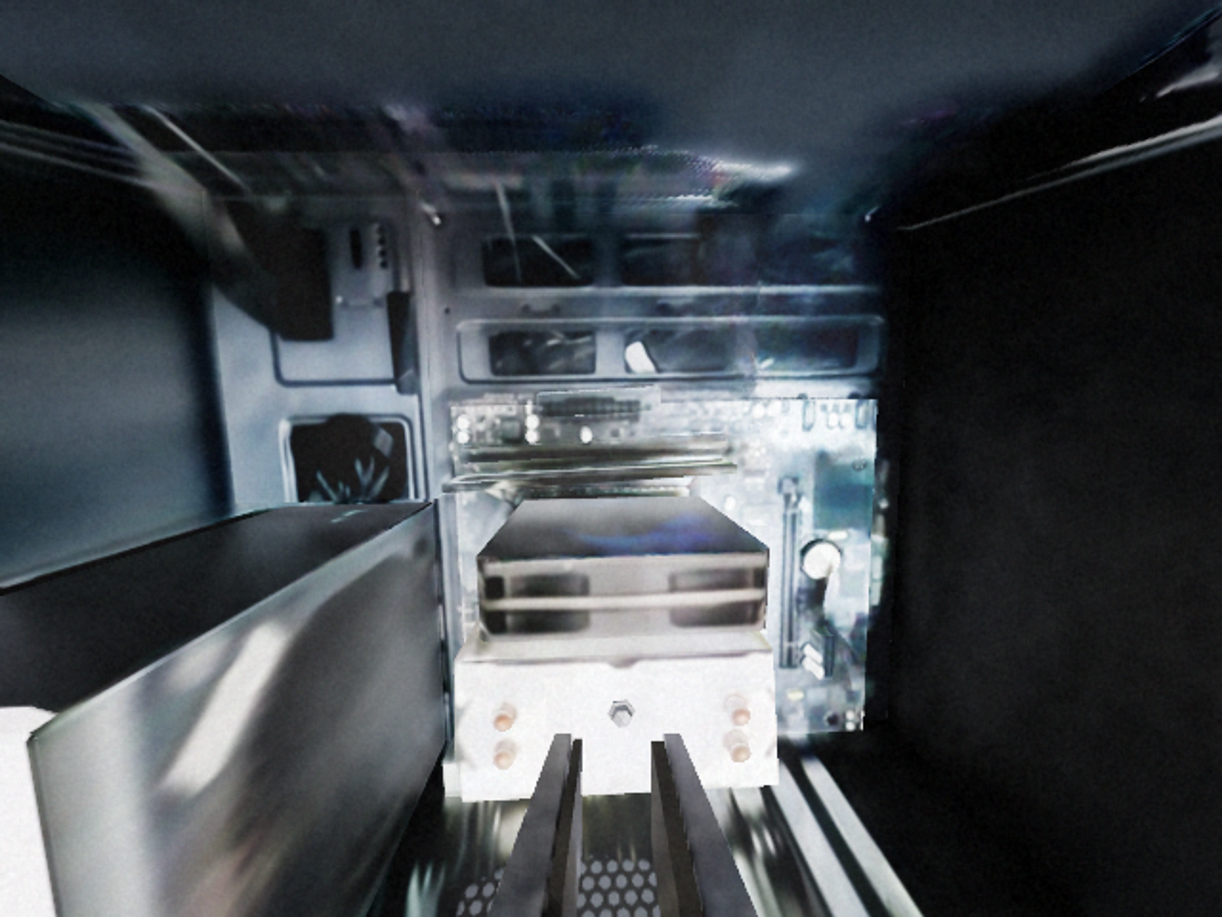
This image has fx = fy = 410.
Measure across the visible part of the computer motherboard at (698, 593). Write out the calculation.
True size ≈ 23.1 cm
Edge pixels: (462, 595), (868, 592)
Size in pixels = √((868 - 462)² + (595 - 592)²) = 406 px
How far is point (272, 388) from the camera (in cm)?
20.4
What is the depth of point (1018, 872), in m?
0.17
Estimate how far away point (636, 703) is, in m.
0.11
